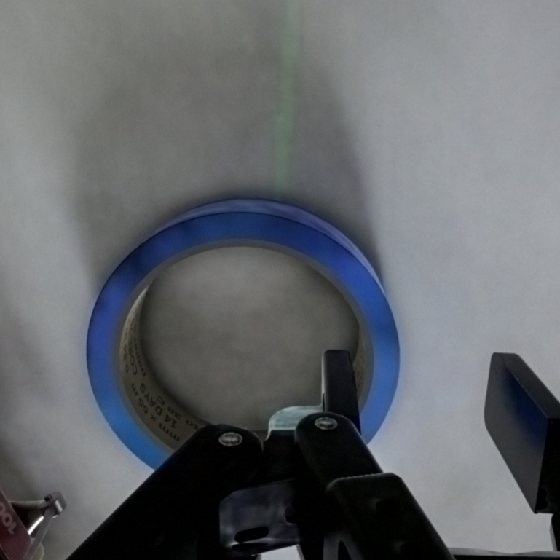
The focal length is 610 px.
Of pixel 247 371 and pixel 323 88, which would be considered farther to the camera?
pixel 247 371

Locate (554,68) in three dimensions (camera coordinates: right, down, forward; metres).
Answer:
(0.084, -0.064, 0.183)

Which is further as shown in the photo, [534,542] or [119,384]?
[534,542]

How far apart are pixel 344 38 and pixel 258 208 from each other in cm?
5.8

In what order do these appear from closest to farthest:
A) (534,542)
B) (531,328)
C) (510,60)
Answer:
(510,60) → (531,328) → (534,542)

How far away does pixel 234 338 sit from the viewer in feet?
0.701

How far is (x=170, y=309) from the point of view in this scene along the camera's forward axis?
0.211 metres

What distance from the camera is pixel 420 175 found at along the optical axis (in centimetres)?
19.4

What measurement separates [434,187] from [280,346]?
2.95 inches

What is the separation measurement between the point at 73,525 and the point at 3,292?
9.6 cm

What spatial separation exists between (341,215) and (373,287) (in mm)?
31

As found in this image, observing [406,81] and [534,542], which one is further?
[534,542]

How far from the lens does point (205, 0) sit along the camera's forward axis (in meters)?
0.181

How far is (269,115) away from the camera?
191 mm

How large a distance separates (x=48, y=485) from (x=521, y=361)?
0.585ft

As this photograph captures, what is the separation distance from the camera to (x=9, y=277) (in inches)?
8.27

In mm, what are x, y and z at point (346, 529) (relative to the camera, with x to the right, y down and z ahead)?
(9, 36, 89)

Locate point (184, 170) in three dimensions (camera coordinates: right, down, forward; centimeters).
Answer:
(-3.1, -3.5, 19.7)

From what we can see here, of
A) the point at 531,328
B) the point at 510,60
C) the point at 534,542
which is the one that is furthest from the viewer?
the point at 534,542

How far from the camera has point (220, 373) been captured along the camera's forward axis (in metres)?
0.218

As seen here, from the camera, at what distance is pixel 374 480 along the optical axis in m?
0.096

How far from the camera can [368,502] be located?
9.0 cm
